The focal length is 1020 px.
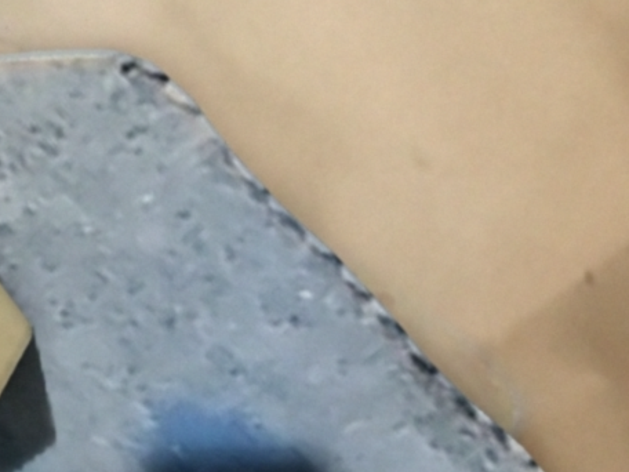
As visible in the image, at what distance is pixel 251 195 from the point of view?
0.263 m

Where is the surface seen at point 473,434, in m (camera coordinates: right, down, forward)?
(0.043, 0.054, 0.279)

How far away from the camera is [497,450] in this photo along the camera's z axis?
28.0 cm

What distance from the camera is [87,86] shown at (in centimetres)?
25.4

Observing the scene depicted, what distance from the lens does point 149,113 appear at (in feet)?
0.843

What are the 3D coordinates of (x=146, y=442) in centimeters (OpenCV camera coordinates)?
(-4.5, 5.6, 27.0)

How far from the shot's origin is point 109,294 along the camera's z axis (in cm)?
26.3

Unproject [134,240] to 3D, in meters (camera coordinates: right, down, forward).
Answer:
(-0.047, 0.001, 0.262)

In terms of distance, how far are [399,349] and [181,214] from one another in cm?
6.8

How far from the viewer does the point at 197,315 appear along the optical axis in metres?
0.266

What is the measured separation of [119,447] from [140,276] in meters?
0.047

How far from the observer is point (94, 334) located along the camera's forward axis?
264 millimetres

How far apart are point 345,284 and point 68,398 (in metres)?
0.080

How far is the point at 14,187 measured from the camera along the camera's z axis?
0.256 metres

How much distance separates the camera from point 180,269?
264mm

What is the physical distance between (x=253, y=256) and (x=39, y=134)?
2.48 inches
